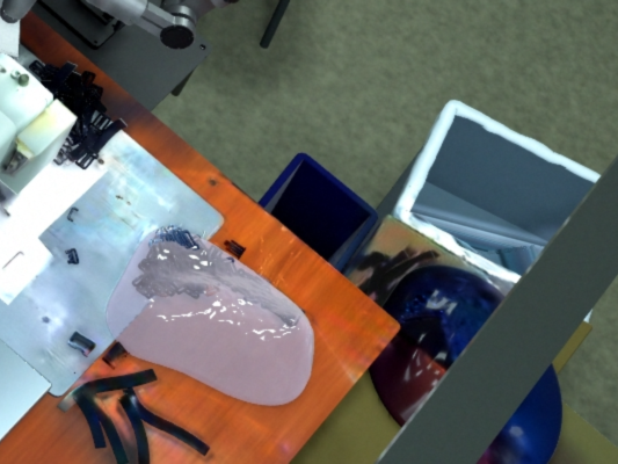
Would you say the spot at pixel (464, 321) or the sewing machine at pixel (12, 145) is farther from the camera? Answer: The spot at pixel (464, 321)
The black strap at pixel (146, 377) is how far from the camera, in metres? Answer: 3.82 m
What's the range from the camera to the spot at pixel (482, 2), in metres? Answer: 5.52 m
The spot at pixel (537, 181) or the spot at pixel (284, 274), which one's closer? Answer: The spot at pixel (284, 274)
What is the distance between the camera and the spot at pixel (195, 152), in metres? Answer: 4.08 m
